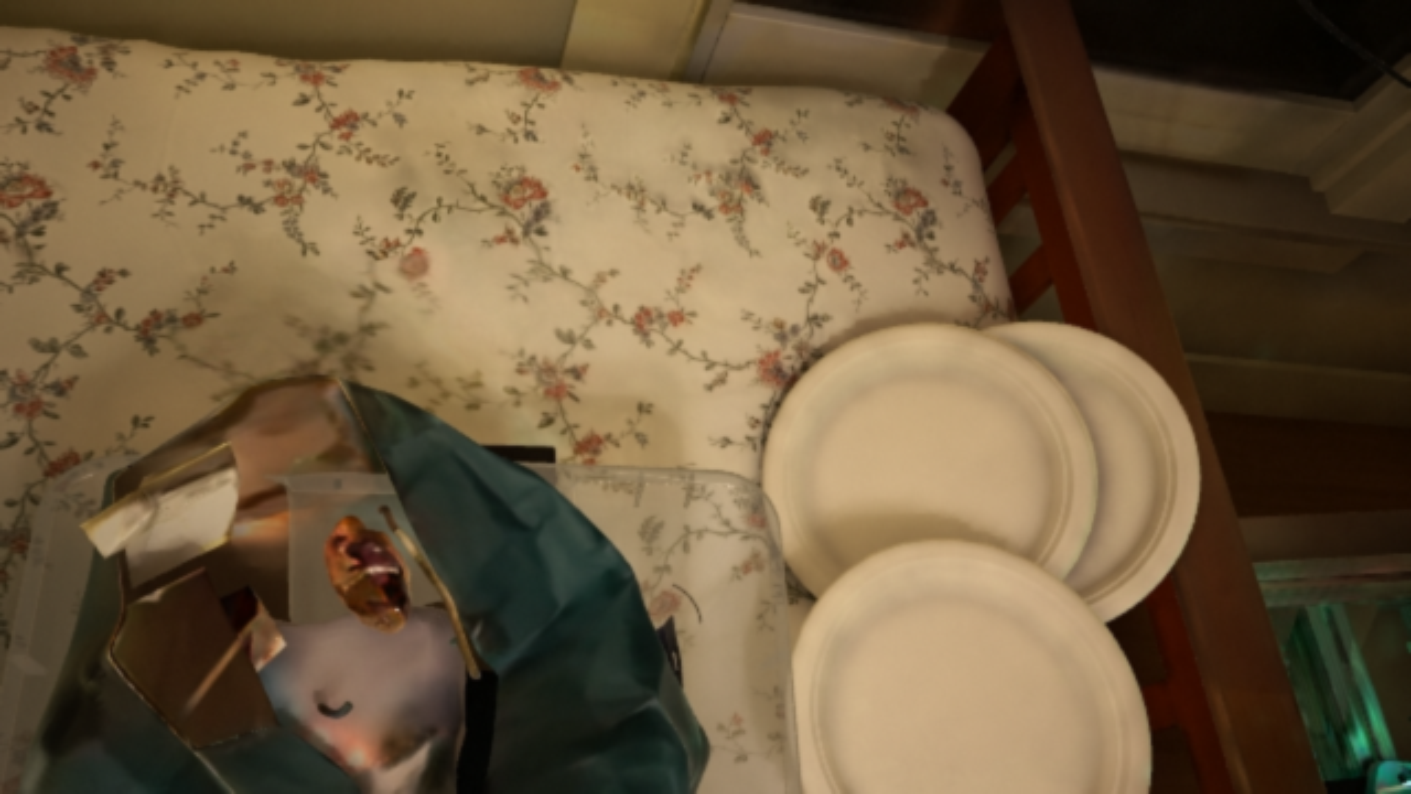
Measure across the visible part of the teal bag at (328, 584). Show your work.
Real size ≈ 26.8 cm
Edge pixels: (86, 584), (638, 584)
Size in pixels = 638 − 86 = 552 px
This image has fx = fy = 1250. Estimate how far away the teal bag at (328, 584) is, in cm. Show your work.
Depth = focal length × real size ÷ size in pixels = 1250 × 26.8 ÷ 552 = 60.7 cm
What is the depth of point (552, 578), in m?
0.65
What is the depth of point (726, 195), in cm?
108.6
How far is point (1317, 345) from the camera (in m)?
2.00
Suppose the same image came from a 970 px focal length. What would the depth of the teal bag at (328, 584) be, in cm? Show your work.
Depth = focal length × real size ÷ size in pixels = 970 × 26.8 ÷ 552 = 47.1 cm
